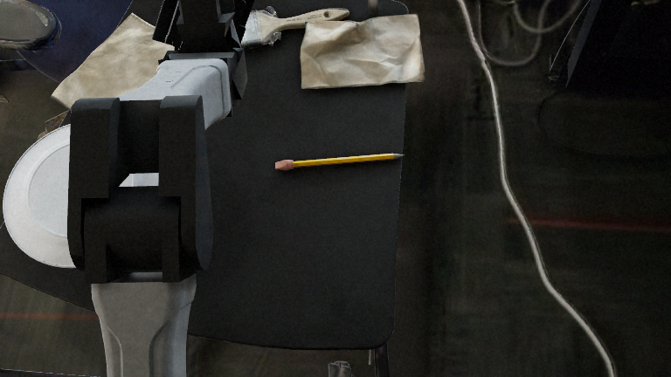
Estimate how far from the lens the beige cloth at pixel (321, 53) is. Roughly is fine.
106 centimeters
depth from camera for the yellow pencil at pixel (298, 164)
Roughly is fine.
100 centimeters
Can you measure the surface at (140, 50) to the beige cloth at pixel (321, 53)? Roughly is fine.
25 centimeters
What's the distance from my viewpoint to the surface at (175, 8)? Roughly is fine.
92 centimeters
How far away does the surface at (160, 33) sit from the point where this was shot? Roughly is fine.
93 centimeters
how far away is the surface at (140, 50) from the camera in this shot
Roughly is fine.
109 centimeters
